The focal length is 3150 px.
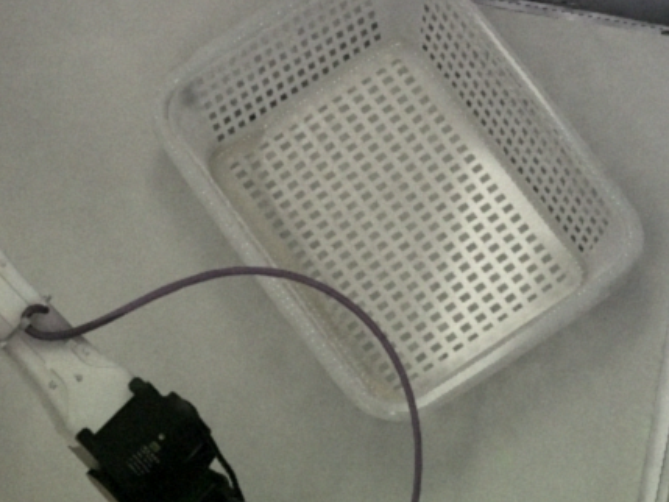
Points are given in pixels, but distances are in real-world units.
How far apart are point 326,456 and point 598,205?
291mm

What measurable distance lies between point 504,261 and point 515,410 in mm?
126

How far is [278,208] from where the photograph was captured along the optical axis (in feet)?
8.411

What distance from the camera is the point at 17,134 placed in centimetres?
260.1

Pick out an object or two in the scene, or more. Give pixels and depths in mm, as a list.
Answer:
- white plastic basket (178, 133): 2507 mm

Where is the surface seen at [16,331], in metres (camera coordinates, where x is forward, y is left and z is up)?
(2.202, 0.222, -0.056)

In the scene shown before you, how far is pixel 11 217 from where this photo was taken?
8.444 feet

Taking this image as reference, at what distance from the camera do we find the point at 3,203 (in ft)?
8.460

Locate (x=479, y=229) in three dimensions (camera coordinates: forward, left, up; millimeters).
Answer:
(2552, -118, 17)

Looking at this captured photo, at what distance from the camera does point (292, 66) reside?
2.563 m

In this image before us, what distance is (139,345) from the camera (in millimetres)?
2528

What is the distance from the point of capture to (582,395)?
2.497 meters

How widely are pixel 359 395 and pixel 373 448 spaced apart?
10.9 centimetres

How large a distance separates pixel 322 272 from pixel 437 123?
0.528 ft

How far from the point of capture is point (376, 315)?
2.526m
